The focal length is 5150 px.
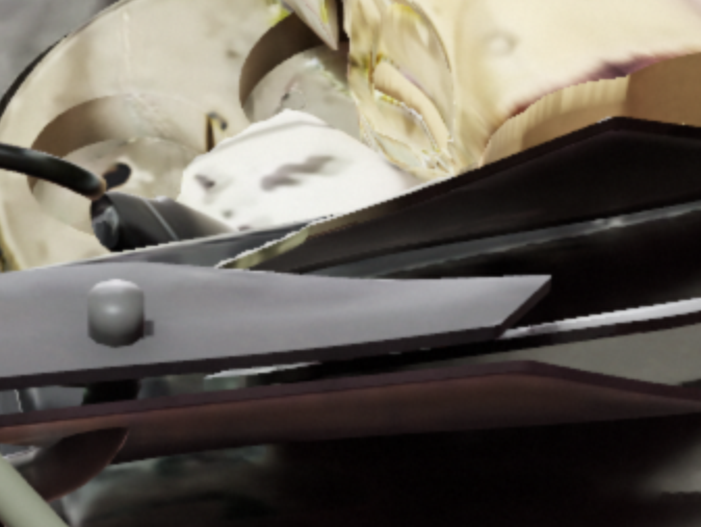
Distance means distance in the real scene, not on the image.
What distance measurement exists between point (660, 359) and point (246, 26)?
0.187m

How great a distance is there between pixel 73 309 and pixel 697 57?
7.64 inches

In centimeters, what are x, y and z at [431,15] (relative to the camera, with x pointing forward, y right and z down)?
(91.4, 1.4, -4.4)

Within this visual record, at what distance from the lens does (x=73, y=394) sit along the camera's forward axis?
0.824 metres

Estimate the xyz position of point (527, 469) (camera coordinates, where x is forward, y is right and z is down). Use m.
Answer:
(0.813, 0.028, 0.033)

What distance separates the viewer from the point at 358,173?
0.930 m

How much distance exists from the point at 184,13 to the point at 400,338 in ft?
0.833

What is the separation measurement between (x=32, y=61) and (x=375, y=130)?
0.286 ft

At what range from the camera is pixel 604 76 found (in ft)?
2.975

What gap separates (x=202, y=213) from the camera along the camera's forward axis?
900 mm

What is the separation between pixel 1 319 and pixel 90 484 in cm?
6.1

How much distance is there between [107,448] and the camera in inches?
30.05

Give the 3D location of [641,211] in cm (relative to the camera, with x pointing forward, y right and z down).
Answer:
(85.1, 4.8, -0.9)

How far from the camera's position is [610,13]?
35.99 inches

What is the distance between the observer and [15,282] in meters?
0.765

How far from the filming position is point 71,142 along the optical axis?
98.6cm

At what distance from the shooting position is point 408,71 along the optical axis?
938mm
